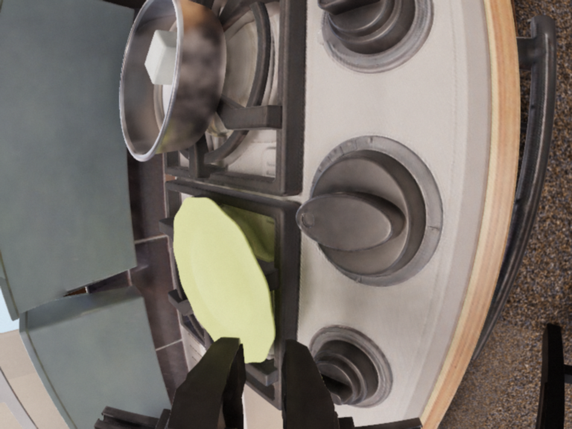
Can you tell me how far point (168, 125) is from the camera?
118mm

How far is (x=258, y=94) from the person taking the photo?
0.126 m

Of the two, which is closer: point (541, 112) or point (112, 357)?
point (541, 112)

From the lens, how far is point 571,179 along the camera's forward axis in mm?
368

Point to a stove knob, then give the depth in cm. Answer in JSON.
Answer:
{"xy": [375, 207], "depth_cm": 8.5}

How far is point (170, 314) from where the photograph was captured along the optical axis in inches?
11.79

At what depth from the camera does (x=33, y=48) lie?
0.415ft

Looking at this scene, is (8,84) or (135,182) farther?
(135,182)

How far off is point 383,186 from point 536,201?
95 millimetres

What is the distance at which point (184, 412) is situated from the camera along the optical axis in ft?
0.209

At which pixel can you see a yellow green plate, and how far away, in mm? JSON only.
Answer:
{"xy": [204, 231], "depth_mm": 155}

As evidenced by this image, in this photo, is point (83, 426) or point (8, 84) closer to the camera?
point (8, 84)

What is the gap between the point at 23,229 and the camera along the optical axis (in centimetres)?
14.8

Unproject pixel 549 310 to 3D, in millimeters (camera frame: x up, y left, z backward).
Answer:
(-200, -547, -417)

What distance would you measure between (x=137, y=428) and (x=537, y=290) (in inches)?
26.79

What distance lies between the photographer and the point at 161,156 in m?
0.265

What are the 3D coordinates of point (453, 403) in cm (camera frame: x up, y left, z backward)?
(-50.3, -44.7, -58.5)

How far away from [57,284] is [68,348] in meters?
0.059

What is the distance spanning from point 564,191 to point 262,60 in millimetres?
599
